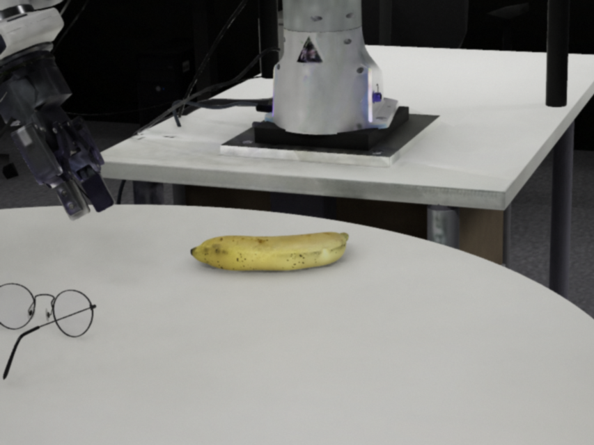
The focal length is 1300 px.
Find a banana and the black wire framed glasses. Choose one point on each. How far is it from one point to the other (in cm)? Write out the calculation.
Banana: pixel (282, 259), depth ~ 143.6 cm
Black wire framed glasses: pixel (67, 306), depth ~ 127.1 cm
Offset across the image ~ 20.5 cm
Depth offset = 143.6 - 127.1 = 16.5 cm
Total distance = sqrt(offset across the image**2 + depth offset**2) = sqrt(20.5**2 + 16.5**2) = 26.3 cm
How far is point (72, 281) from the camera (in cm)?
142.9
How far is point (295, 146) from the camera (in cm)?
181.7
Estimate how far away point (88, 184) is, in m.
1.375
